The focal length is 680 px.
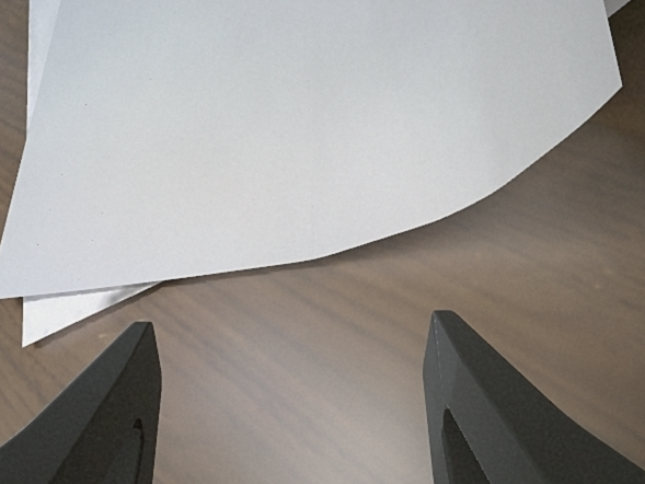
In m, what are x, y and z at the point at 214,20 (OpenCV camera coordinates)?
(-0.047, -0.095, 0.293)

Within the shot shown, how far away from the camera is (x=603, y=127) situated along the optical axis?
197 mm

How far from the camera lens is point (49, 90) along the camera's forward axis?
0.326 m

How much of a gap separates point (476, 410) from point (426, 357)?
28mm

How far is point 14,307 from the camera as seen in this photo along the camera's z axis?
29.5cm

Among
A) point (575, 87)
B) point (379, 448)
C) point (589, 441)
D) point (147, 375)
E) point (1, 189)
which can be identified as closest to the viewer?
point (589, 441)

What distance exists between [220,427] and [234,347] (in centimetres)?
2.7

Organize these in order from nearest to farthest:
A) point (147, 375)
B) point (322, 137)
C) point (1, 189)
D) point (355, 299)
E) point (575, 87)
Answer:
point (147, 375)
point (575, 87)
point (355, 299)
point (322, 137)
point (1, 189)

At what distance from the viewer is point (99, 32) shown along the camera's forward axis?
0.327 m

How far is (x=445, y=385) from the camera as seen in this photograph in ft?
0.311

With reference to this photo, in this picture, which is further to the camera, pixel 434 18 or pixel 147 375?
pixel 434 18

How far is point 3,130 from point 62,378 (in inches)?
6.34

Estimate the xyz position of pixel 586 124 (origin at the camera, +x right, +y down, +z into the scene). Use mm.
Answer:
(76, -34, 200)

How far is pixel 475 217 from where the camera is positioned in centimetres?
20.5

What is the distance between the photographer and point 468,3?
18.9cm

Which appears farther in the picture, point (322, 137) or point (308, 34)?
point (308, 34)

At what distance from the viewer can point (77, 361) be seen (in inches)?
10.35

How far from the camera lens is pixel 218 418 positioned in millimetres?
221

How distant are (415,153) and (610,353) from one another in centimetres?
7.5

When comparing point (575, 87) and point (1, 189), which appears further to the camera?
point (1, 189)

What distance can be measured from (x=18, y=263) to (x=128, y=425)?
8.91 inches

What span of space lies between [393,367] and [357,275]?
0.109ft

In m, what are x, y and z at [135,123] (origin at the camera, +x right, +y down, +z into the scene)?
(-0.081, -0.051, 0.290)
